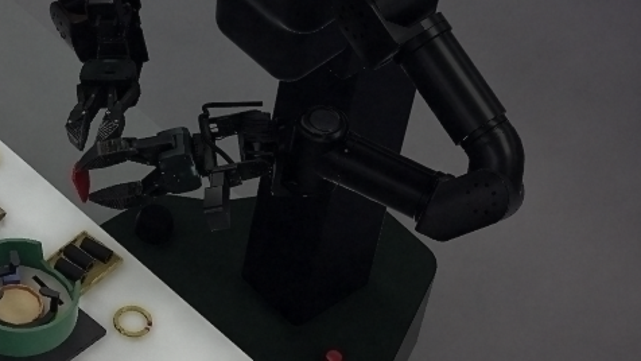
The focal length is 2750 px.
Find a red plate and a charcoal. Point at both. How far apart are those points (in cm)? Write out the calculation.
Red plate: at (80, 179), depth ≈ 387.9 cm
Charcoal: at (81, 255), depth ≈ 408.6 cm
Difference in the image plane ≈ 11.7 cm
Depth difference = 408.6 − 387.9 = 20.7 cm
Total distance = √(difference in the image plane² + depth difference²) = √(11.7² + 20.7²) = 23.8 cm
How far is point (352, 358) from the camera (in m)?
4.640
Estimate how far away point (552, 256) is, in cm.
528.6
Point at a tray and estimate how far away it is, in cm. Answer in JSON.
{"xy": [116, 261], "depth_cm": 411.4}
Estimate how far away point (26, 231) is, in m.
4.143
